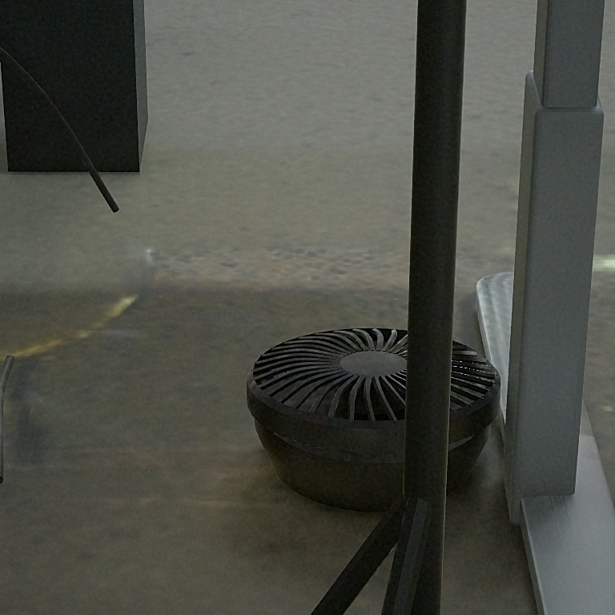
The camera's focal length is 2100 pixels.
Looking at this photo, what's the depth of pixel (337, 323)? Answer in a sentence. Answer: It's 1.95 meters away.
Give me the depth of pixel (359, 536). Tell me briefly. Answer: About 1.65 meters.
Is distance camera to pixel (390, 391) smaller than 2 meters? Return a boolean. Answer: True
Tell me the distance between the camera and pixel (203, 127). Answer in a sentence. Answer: It's roughly 2.35 meters from the lens.
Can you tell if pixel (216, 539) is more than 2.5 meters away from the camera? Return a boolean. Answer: False
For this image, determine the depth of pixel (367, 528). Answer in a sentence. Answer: It's roughly 1.66 meters from the lens.
